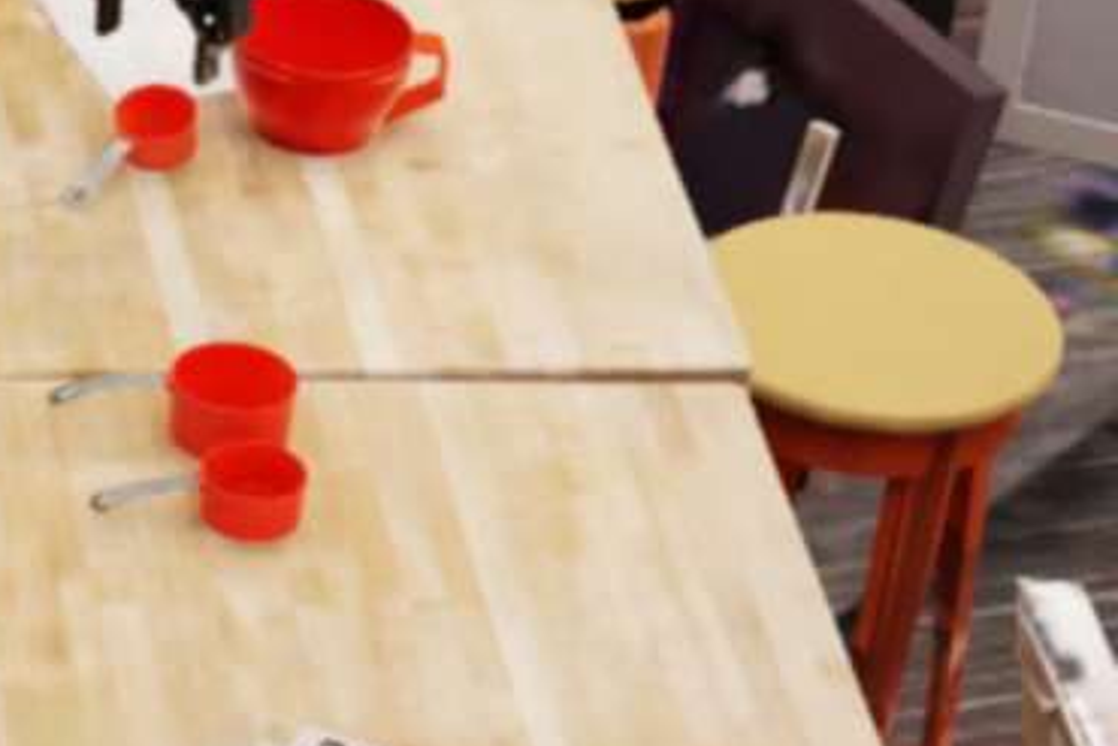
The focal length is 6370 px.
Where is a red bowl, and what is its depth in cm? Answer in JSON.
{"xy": [321, 67], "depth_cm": 478.4}
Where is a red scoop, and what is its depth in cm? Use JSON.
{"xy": [234, 481], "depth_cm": 433.8}
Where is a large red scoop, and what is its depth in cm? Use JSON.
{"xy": [213, 406], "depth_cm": 441.7}
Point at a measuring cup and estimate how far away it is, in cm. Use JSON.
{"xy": [155, 116], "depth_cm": 470.8}
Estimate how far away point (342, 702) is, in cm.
414.6
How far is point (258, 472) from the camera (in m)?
4.335
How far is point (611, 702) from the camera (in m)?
4.173
